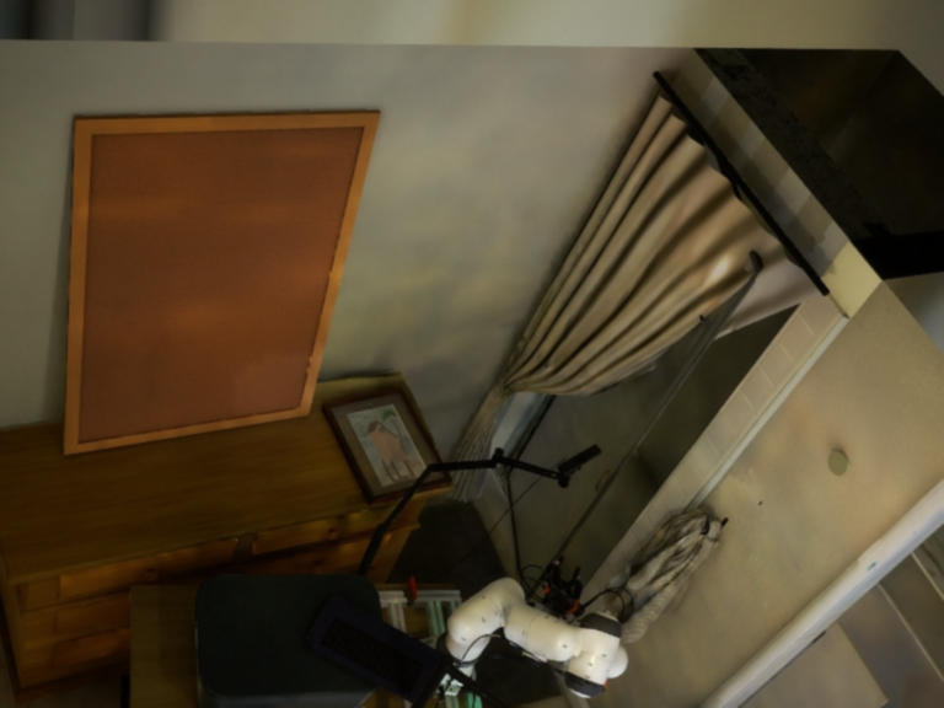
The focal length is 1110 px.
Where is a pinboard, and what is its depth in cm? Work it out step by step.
Location: (216, 333)
Edge pixels: (68, 277), (339, 285)
Span in pixels = √((339 - 68)² + (285 - 277)²) = 271 px
Real span ≈ 76.1 cm
Depth = focal length × real span / span in pixels = 1110 × 76.1 / 271 = 311.7 cm
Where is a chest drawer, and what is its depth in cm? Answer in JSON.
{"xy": [71, 653], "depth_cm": 347.7}
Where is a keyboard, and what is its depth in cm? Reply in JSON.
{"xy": [403, 674], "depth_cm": 304.3}
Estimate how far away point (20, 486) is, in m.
3.13
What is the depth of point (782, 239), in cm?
286.3
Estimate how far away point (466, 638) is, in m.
2.96
